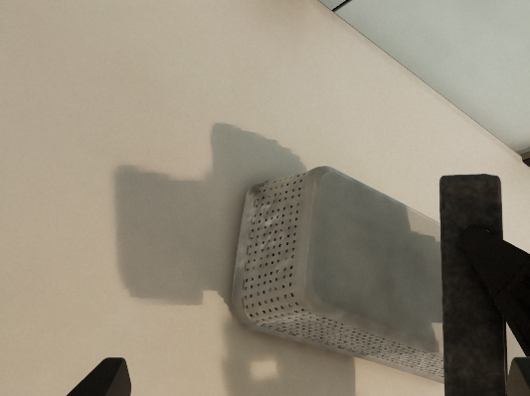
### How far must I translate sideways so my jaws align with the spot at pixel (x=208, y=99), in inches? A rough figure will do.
Taken left-right from the claw, the spot at pixel (x=208, y=99) is located 3 inches left.

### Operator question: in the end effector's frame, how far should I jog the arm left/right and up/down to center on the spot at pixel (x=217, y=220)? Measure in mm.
The alignment correction needed for the spot at pixel (x=217, y=220) in the gripper's frame is 62 millimeters left and 103 millimeters down.

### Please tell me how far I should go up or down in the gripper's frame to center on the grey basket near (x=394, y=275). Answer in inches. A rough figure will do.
The gripper's vertical error to the grey basket near (x=394, y=275), expressed in its own frame, is 5 inches down.

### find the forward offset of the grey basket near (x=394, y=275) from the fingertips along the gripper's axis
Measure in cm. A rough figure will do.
Depth-wise, along the approach, the grey basket near (x=394, y=275) lies in front of the fingers by 20 centimeters.

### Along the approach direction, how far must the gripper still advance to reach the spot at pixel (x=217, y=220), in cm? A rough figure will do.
Counting only the direction the gripper points, the spot at pixel (x=217, y=220) is ahead of the jaw tips by 22 centimeters.

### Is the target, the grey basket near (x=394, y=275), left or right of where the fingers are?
With respect to the fingers, the grey basket near (x=394, y=275) is located on the right.

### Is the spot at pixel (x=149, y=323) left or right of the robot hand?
For alignment with the spot at pixel (x=149, y=323), the direction of travel is left.

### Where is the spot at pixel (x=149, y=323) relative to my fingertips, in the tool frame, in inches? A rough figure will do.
Using the gripper's own axes, the move from the fingertips to the spot at pixel (x=149, y=323) is 4 inches left, 5 inches down and 6 inches forward.

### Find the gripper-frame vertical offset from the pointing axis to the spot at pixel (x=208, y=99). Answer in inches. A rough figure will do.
The up/down offset of the spot at pixel (x=208, y=99) from the tool axis, in the gripper frame, is 2 inches down.

